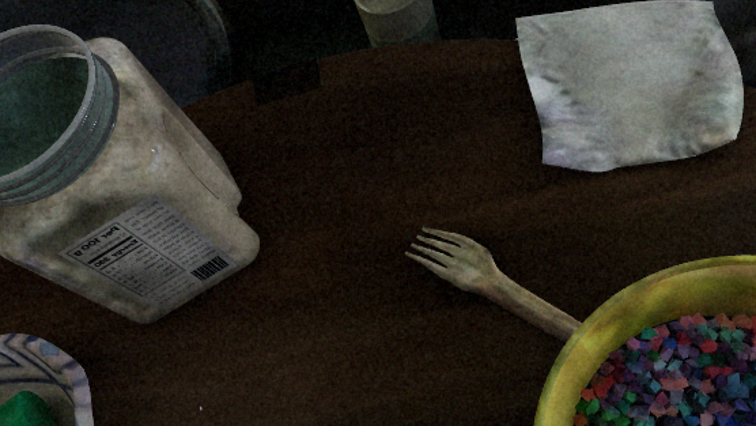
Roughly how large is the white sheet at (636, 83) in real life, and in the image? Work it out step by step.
Actual span ≈ 11.8 cm
Edge pixels: (533, 98), (739, 69)
Span in the image = sqrt((739 - 533)^2 + (98 - 69)^2) = 208 px
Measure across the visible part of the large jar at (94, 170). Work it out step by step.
Actual span ≈ 11.8 cm
Edge pixels: (0, 254), (173, 101)
Span in the image = sqrt((173 - 0)^2 + (254 - 101)^2) = 231 px
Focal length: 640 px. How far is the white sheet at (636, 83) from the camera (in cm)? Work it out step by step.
Depth = focal length * actual span / span in the image = 640 * 11.8 / 208 = 36.3 cm
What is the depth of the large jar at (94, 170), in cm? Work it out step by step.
Depth = focal length * actual span / span in the image = 640 * 11.8 / 231 = 32.7 cm
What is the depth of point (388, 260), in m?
0.381
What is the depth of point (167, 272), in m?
0.359
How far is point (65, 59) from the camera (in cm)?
31.4
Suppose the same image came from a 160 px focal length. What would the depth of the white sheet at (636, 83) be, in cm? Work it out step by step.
Depth = focal length * actual span / span in the image = 160 * 11.8 / 208 = 9.1 cm
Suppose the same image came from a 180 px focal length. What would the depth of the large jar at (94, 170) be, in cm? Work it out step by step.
Depth = focal length * actual span / span in the image = 180 * 11.8 / 231 = 9.2 cm
